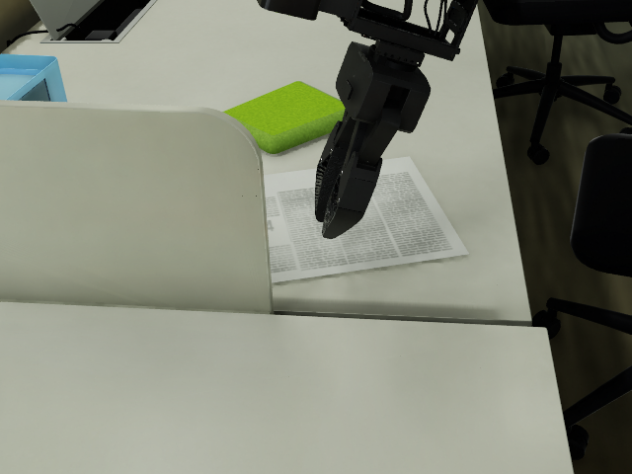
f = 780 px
Input: Which is farther away in this picture, the spot at pixel (53, 5) or the spot at pixel (411, 97)?
1. the spot at pixel (53, 5)
2. the spot at pixel (411, 97)
Output: 1. the spot at pixel (53, 5)
Input: Tell me how far into the scene the spot at pixel (437, 228) sits, measured from the camera.
1. 3.42 m
2. 0.81 m
3. 1.67 m
Output: 2. 0.81 m
Input: Compute the depth of the spot at pixel (147, 9) in camera coordinates.
1. 0.87 m
2. 1.46 m
3. 2.47 m
Output: 2. 1.46 m
Input: Camera distance of the spot at pixel (45, 39)?
1. 2.29 m
2. 1.35 m
Output: 2. 1.35 m
Input: What is the depth separation between the spot at pixel (343, 248) and the spot at pixel (62, 29), the farther of the two?
1. 0.59 m
2. 4.94 m
3. 2.43 m
4. 1.19 m
Output: 1. 0.59 m
